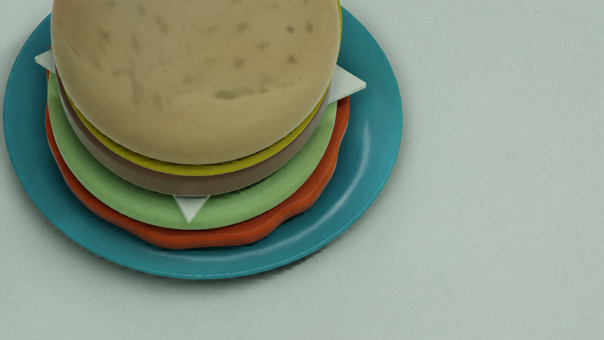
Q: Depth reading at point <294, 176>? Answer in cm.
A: 42.7
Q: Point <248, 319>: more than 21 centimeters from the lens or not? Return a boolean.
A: True
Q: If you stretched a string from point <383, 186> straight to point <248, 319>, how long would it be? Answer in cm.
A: 4.7
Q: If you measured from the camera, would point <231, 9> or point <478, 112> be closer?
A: point <231, 9>
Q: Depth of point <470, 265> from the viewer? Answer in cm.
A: 44.5
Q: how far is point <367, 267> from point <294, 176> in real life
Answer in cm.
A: 3.4
